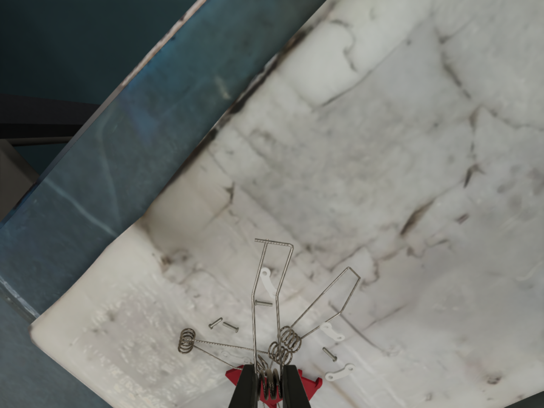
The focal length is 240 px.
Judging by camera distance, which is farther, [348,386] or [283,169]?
[348,386]

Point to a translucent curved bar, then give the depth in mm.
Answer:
(232, 358), 163 mm

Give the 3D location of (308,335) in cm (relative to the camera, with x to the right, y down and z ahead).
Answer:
(2.3, 8.3, 15.0)

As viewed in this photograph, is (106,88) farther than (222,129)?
Yes

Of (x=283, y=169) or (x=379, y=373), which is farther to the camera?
(x=379, y=373)

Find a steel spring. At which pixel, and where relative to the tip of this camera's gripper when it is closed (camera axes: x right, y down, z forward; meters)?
(271,381), offset (0.001, -0.002, -0.005)

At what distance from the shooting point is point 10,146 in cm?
41.0

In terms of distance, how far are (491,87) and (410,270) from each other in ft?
0.309

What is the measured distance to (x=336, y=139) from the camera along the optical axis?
0.387 feet

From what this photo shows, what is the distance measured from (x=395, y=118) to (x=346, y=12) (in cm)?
5.1

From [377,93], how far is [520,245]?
0.108m

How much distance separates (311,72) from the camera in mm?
111

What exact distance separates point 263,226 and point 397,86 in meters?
0.094

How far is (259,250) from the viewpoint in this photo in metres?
0.138

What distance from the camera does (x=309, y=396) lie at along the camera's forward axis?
0.533ft

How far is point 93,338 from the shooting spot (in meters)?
0.179

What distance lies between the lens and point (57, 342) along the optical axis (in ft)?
0.611

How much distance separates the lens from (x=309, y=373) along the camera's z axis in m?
0.160

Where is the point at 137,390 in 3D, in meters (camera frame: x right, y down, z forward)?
(-0.107, 0.149, 0.191)
